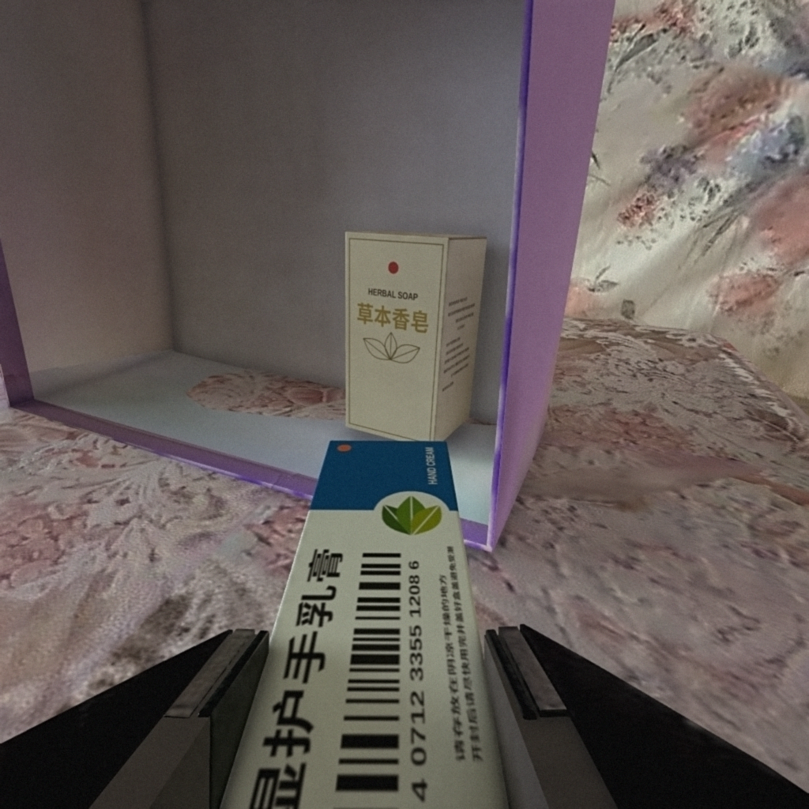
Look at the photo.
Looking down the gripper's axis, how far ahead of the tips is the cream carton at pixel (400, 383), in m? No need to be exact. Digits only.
0.16
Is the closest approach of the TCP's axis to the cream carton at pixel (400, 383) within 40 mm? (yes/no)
No.
